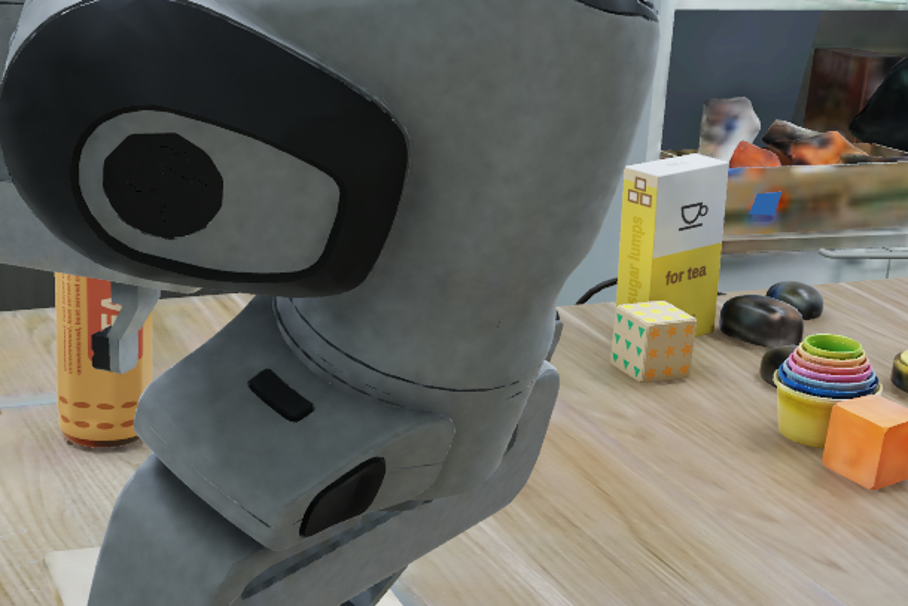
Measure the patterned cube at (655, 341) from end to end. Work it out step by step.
Actual size ≈ 7.3 cm
Edges: (613, 337), (693, 346)
Apparent size = √((693 - 613)² + (346 - 337)²) = 81 px
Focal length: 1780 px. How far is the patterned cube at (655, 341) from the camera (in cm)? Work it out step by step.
Depth = focal length × actual size / apparent size = 1780 × 7.3 / 81 = 160.4 cm
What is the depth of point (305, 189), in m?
0.47
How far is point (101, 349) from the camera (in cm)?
81.9
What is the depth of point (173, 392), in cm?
53.0
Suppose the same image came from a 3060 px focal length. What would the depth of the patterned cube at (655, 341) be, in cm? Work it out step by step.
Depth = focal length × actual size / apparent size = 3060 × 7.3 / 81 = 275.8 cm
